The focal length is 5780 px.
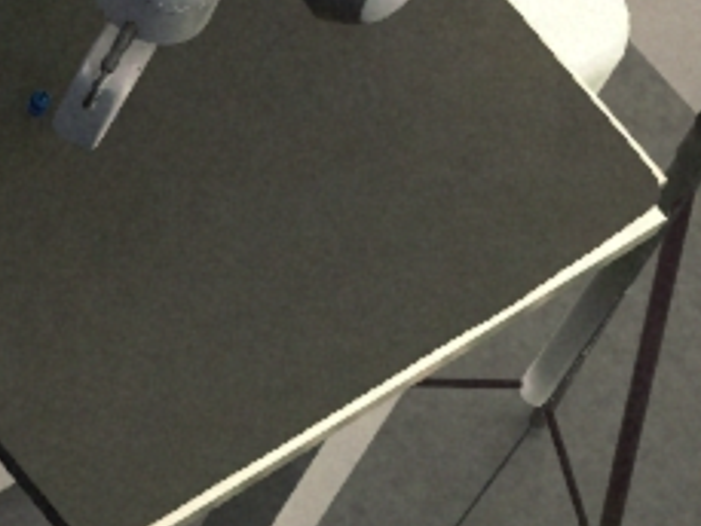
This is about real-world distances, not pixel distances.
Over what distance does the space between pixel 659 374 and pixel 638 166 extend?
98.1cm

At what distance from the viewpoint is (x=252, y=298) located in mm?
4185

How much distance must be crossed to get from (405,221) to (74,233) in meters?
0.259

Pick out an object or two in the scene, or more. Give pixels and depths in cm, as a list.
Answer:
- light stand [549,383]: 467.8 cm

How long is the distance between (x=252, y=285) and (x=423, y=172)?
0.596ft

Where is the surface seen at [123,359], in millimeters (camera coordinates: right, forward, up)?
(-162, 4123, -69)

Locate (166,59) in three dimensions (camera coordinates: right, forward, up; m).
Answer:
(-0.136, 4.271, 0.150)

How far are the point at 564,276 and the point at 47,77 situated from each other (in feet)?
1.349

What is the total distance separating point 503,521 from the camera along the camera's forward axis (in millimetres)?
5183

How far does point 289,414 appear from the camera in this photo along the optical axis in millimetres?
4143

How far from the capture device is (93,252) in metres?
4.162

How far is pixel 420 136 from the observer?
4.309 m

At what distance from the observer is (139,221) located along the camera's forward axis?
164.91 inches

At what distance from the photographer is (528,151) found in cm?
433.3

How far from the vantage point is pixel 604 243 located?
4.312 metres
